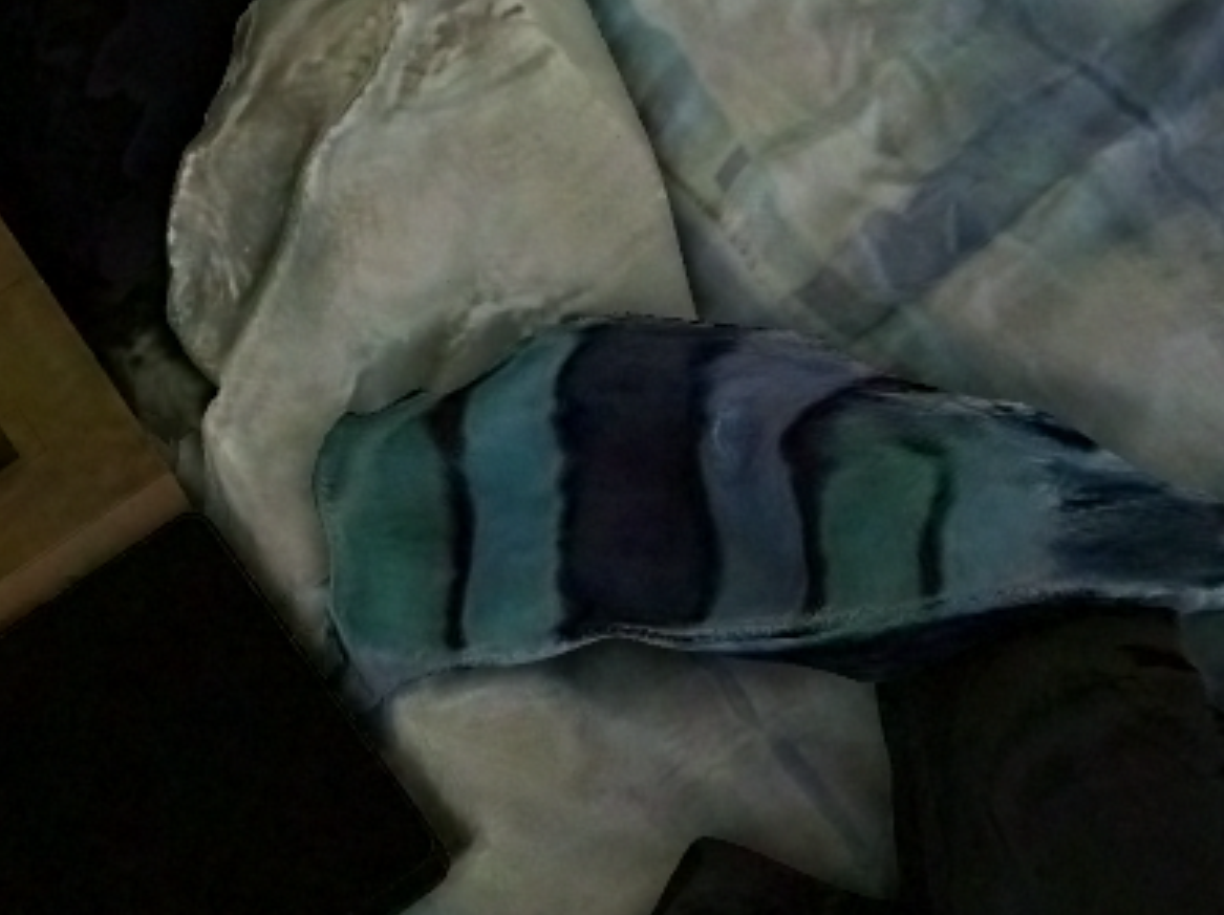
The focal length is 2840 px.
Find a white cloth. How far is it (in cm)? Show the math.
Pixel: (316, 262)
Edge pixels: (195, 364), (640, 119)
Size in pixels = √((640 − 195)² + (364 − 119)²) = 508 px
True size ≈ 23.9 cm
Depth = focal length × true size / size in pixels = 2840 × 23.9 / 508 = 133.6 cm
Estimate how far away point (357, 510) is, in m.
1.294
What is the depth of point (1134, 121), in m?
1.251
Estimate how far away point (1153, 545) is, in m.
1.102
